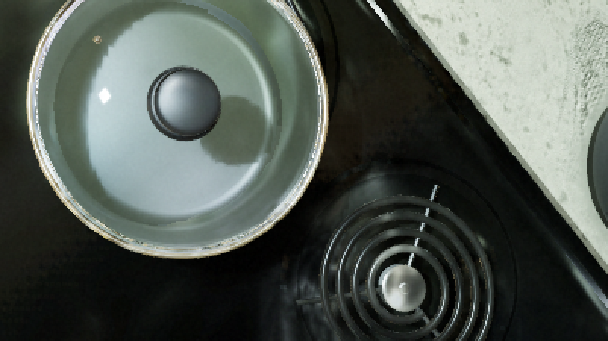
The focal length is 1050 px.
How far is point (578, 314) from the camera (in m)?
0.814
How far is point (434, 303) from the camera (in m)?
0.820
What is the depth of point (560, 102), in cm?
88.4
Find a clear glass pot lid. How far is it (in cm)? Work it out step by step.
Position in the image: (179, 79)
Opposite edges: (27, 107), (328, 107)
Span in pixels = 328 − 27 = 301 px
Real span ≈ 19.5 cm
Distance = focal length × real span ÷ span in pixels = 1050 × 19.5 ÷ 301 = 68.0 cm
